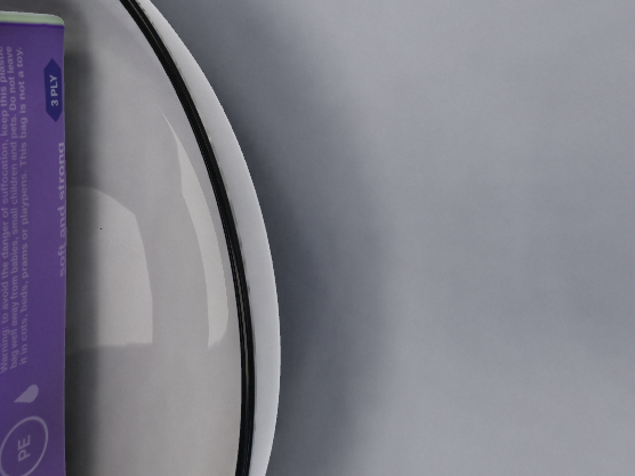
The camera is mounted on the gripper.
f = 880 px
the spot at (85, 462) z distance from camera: 20.5 cm
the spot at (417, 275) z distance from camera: 16.2 cm
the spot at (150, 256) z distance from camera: 18.5 cm
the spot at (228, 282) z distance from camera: 17.4 cm
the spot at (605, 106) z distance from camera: 14.0 cm
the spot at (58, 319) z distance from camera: 18.7 cm
